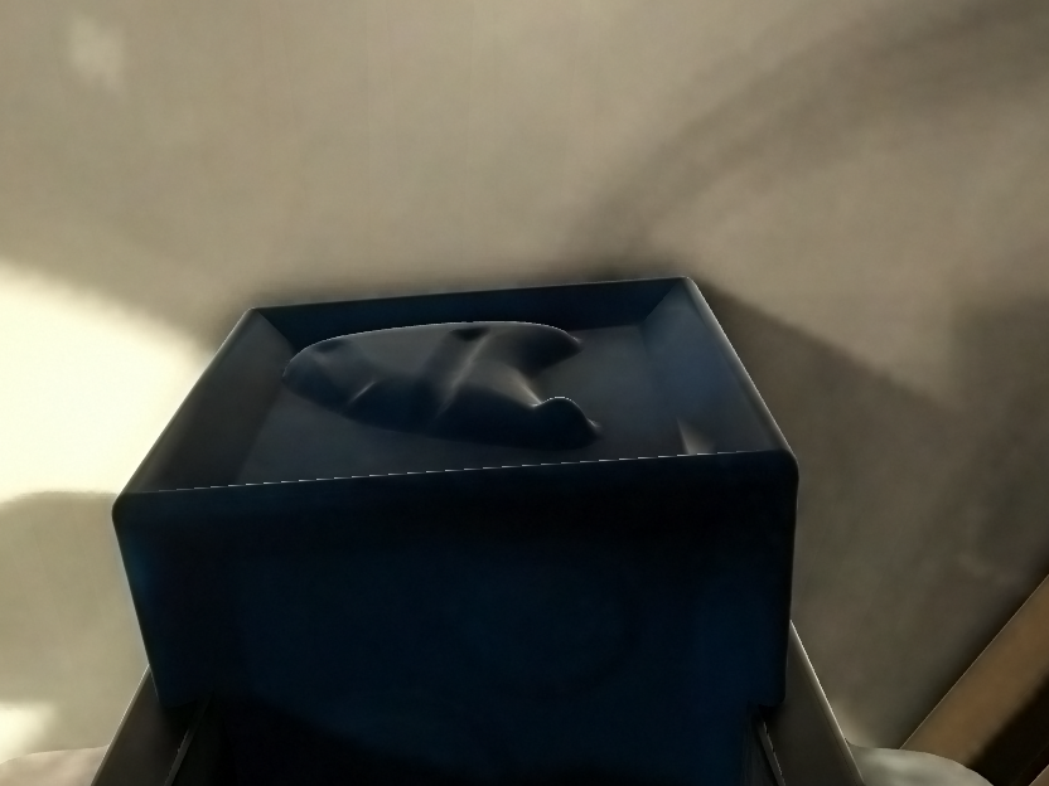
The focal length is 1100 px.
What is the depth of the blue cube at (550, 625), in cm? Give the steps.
Physical size ≈ 5.3 cm
Edge pixels: (145, 648), (790, 612)
Apparent size = √((790 − 145)² + (648 − 612)²) = 646 px
Depth = focal length × physical size / apparent size = 1100 × 5.3 / 646 = 9.0 cm
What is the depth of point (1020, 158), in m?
0.126
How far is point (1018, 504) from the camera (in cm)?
14.6
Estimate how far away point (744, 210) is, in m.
0.129
